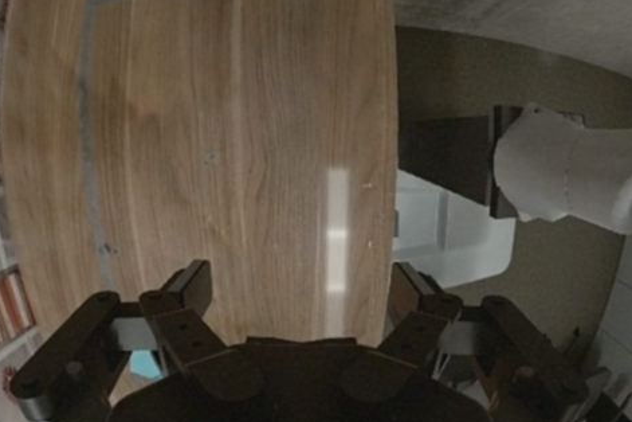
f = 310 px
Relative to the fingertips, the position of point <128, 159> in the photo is higher.
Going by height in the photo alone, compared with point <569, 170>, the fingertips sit lower.
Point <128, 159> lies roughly 0.390 m from the fingertips.
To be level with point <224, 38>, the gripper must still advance 0.279 m.
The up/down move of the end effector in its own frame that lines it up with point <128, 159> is 0.044 m up.
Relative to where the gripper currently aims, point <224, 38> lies 0.105 m left and 0.211 m up.
